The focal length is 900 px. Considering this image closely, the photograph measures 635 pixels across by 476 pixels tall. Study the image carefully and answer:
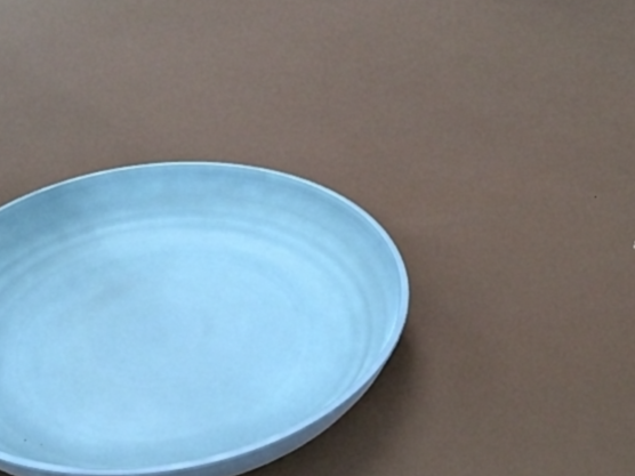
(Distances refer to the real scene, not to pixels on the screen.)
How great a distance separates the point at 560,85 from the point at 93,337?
35.1 centimetres

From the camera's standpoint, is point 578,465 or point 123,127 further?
point 123,127

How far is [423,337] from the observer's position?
0.369m

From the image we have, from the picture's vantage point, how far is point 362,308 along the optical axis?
37.2cm

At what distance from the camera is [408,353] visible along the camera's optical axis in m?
0.361

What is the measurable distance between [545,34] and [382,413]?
0.402m

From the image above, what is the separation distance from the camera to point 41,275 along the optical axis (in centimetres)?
40.0

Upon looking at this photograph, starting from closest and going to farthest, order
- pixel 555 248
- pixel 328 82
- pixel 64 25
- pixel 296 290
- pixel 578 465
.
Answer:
1. pixel 578 465
2. pixel 296 290
3. pixel 555 248
4. pixel 328 82
5. pixel 64 25

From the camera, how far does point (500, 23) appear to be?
0.668m

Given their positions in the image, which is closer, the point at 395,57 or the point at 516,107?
the point at 516,107

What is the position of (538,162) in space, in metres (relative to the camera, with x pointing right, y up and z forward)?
(0.119, 0.041, 0.490)

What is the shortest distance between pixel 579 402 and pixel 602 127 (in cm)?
23.4

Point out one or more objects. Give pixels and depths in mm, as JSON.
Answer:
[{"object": "light blue plate", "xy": [165, 361], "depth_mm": 352}]

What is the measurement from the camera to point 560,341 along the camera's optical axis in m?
0.367

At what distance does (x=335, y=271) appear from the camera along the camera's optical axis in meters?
0.396

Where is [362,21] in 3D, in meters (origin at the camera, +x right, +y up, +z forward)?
(0.034, 0.164, 0.678)

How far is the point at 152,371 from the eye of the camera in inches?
13.65

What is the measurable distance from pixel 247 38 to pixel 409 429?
0.400 meters
